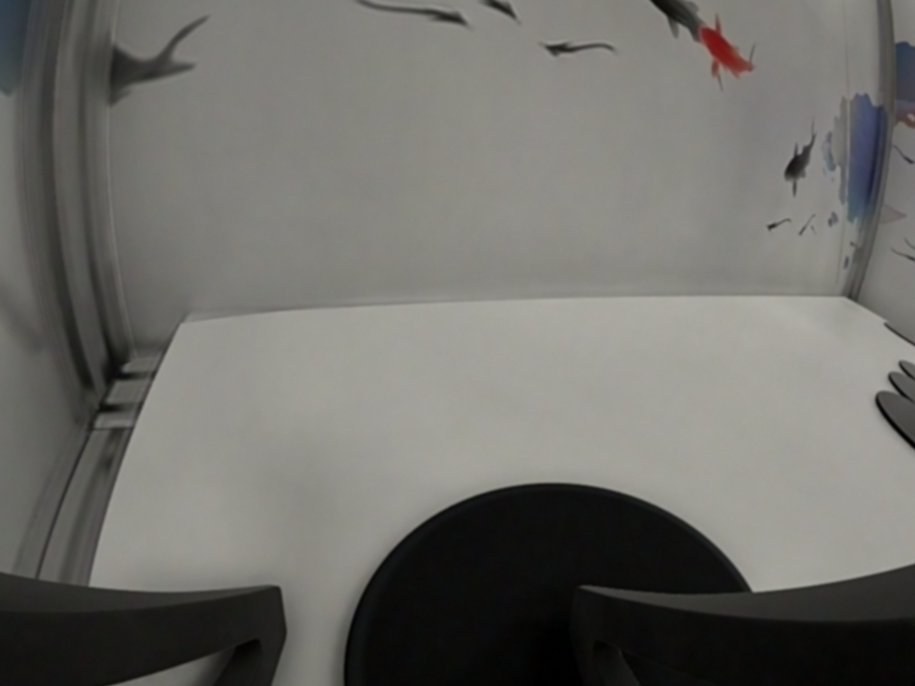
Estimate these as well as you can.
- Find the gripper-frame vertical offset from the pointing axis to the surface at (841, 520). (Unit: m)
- down: 0.013 meters
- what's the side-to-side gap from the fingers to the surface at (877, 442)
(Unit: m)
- right: 0.278 meters
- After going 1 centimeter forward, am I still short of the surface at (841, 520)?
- yes
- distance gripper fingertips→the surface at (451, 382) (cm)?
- 11.2 centimeters
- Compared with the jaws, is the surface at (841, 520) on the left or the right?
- right
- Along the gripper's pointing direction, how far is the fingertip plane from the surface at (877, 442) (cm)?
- 6.5 centimeters
